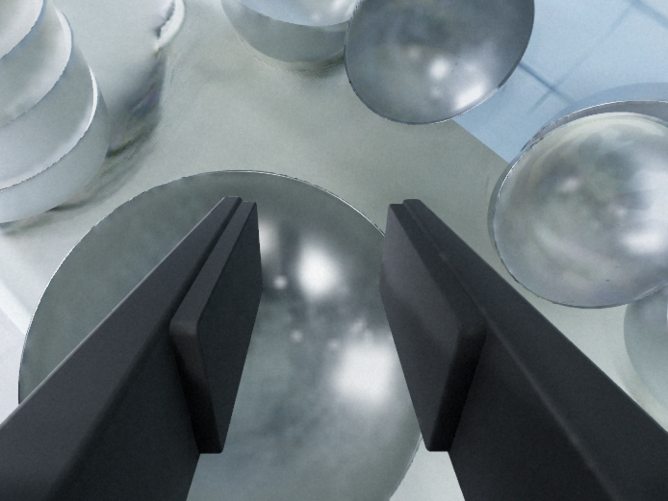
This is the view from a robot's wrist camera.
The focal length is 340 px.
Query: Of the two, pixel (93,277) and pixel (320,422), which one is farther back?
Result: pixel (320,422)
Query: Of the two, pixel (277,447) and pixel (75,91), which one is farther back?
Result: pixel (75,91)
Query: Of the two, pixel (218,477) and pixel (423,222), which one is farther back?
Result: pixel (218,477)
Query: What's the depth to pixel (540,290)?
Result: 8.9 inches
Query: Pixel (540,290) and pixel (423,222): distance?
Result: 8.2 inches
